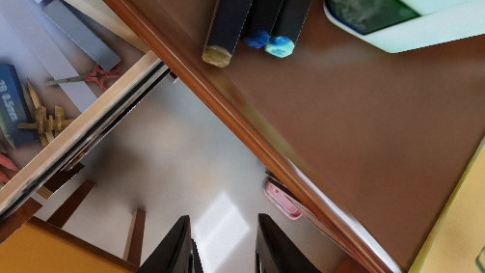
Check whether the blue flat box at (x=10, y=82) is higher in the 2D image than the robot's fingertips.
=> Yes.
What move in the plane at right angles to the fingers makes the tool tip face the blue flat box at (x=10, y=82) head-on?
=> 0.259 m to the left and 0.013 m up, then it's aligned.
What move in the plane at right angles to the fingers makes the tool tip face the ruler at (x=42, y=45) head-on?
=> 0.231 m to the left and 0.055 m up, then it's aligned.
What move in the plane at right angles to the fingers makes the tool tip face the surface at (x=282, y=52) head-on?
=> 0.030 m to the right and 0.064 m up, then it's aligned.
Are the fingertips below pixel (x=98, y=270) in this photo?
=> No.
